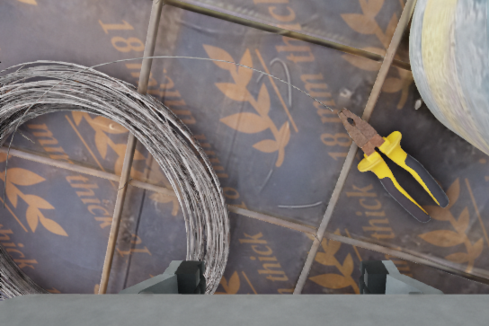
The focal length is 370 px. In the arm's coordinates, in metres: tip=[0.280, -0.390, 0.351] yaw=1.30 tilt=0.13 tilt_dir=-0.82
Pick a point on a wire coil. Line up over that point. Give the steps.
Wire coil: pixel (192, 165)
Spot straight below the gripper: (302, 132)
Offset right in the image ≈ -0.145 m
Offset up in the image ≈ -0.041 m
Image right, in the arm's axes = (cos(yaw), sin(yaw)) = (cos(1.30), sin(1.30)) = (0.267, 0.964)
Image up, in the arm's axes = (-sin(yaw), cos(yaw)) = (-0.964, 0.267)
Move = offset right × image right + offset up × image up = -0.145 × (0.267, 0.964) + (-0.041) × (-0.964, 0.267) = (0.001, -0.151) m
Goal = tip + move = (0.280, -0.390) + (0.001, -0.151) = (0.281, -0.541) m
Length of the move = √(0.001² + (-0.151)²) = 0.151 m
Lined up to begin with (within 0.02 m)? 0.151 ≥ 0.02, so no
